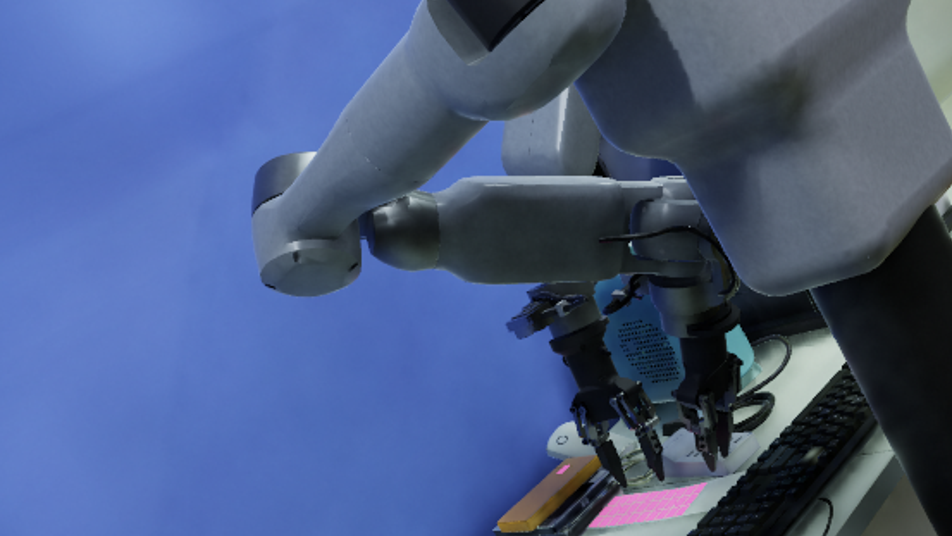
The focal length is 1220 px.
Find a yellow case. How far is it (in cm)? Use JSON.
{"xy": [543, 495], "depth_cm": 151.1}
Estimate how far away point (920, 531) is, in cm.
230.3
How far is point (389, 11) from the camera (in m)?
1.656
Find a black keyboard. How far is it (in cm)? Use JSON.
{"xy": [811, 461], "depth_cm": 126.2}
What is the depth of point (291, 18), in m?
1.546
